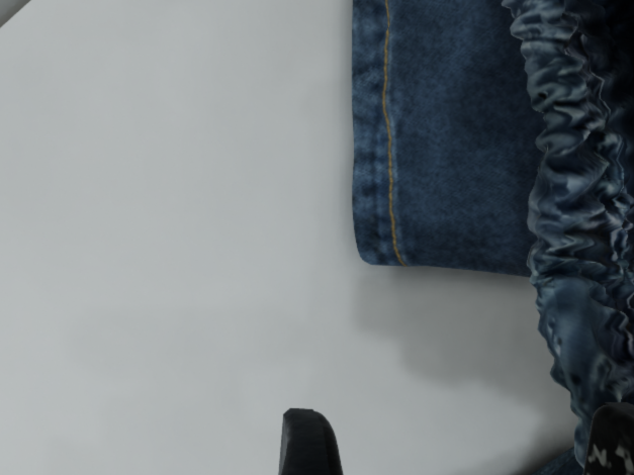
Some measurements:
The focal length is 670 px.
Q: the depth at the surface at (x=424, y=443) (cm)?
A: 26.9 cm
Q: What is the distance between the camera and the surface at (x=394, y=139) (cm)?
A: 25.3 cm
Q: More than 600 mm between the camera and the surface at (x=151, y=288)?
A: No
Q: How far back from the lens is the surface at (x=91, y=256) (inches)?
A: 11.9 in
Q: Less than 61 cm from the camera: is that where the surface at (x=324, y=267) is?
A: Yes
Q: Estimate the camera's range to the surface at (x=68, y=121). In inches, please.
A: 11.8 in
